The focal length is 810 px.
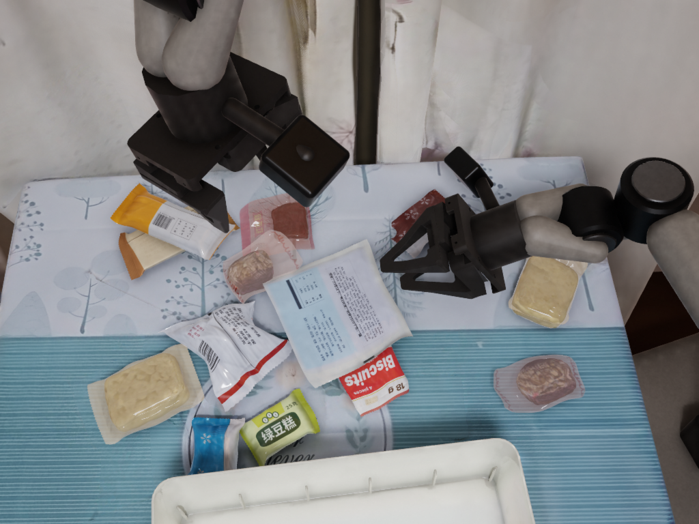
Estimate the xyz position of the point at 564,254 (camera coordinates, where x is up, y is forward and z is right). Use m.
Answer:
(0.007, 0.753, 0.200)

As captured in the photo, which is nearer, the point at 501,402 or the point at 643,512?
the point at 643,512

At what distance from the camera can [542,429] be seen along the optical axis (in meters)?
0.819

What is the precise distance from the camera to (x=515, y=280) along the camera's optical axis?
0.910 m

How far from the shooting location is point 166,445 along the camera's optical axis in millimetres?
813

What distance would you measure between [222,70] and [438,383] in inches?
18.11

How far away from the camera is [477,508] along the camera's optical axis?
775mm

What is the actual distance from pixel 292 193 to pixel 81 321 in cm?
47.3

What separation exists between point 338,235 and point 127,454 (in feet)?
1.100

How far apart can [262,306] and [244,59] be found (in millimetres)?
378

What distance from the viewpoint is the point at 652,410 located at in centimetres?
135.3

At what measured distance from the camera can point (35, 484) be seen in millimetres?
794

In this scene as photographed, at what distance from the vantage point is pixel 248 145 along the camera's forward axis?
1.801 ft

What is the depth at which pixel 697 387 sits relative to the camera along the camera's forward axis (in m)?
1.373

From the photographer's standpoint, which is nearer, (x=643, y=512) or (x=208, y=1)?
(x=208, y=1)

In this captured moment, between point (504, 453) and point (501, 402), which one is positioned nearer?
point (504, 453)

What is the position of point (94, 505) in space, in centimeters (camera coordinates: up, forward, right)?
(-23.6, 78.2, -24.7)

